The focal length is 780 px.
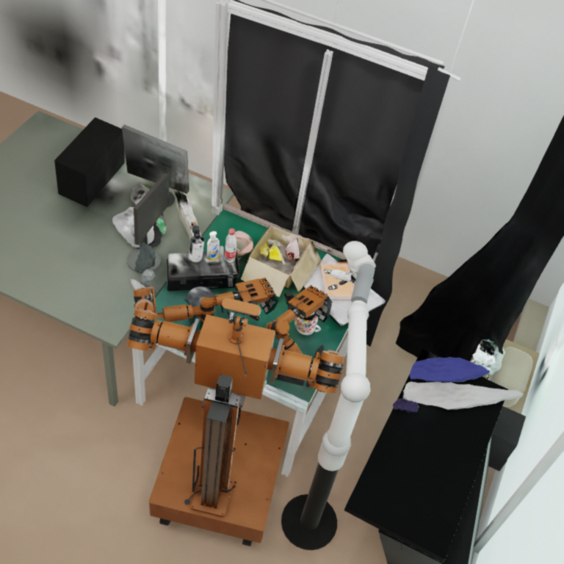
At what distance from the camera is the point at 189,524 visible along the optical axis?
152.37 inches

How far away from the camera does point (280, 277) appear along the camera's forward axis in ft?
13.38

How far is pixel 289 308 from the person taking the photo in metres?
3.69

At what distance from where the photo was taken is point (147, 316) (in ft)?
10.54

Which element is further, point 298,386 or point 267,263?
point 267,263

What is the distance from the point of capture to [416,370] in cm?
388.6

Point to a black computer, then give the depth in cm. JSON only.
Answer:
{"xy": [98, 145], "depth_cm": 435.9}

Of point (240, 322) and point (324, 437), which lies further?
point (324, 437)

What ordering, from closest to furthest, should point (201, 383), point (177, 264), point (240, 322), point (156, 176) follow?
point (240, 322) < point (201, 383) < point (177, 264) < point (156, 176)

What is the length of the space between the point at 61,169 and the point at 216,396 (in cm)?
182.3

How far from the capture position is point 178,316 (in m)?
3.58

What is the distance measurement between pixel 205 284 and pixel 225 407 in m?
1.05

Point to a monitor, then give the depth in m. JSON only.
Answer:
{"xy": [154, 150], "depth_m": 4.201}

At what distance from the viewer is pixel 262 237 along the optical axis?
4239 mm

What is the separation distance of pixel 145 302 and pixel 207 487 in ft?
3.08

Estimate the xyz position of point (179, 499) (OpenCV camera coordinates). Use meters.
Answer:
(-0.501, 1.064, 3.798)

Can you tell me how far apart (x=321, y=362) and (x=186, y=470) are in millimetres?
1135

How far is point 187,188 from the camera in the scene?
4.33 metres

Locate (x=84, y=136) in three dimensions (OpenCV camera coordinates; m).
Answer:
(-1.119, -0.820, 4.393)
